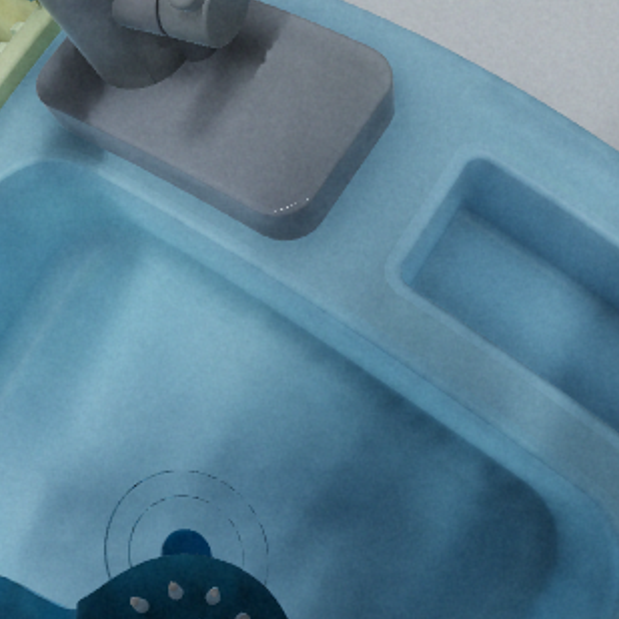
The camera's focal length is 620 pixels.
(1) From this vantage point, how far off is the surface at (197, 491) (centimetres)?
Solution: 19.2 cm.
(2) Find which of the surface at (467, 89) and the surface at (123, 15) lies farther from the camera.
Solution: The farther one is the surface at (467, 89).
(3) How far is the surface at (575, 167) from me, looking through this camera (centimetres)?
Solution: I'd estimate 14.1 cm.
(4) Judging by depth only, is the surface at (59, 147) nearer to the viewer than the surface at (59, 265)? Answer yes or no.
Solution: yes
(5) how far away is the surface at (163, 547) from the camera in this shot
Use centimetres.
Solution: It's 19.0 cm away.
